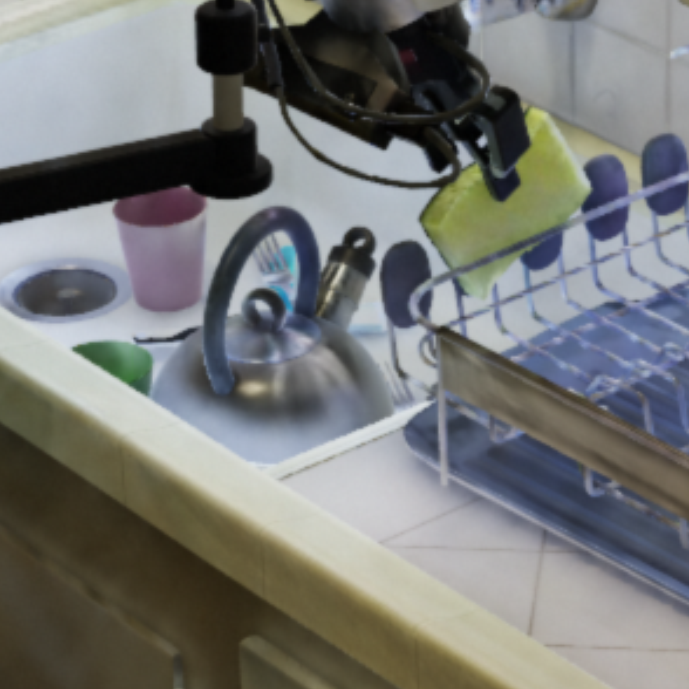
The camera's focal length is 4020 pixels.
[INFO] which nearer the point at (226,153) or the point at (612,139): point at (226,153)
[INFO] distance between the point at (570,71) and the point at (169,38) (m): 0.46
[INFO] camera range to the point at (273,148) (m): 3.40
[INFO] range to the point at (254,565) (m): 2.61
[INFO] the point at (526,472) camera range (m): 2.66
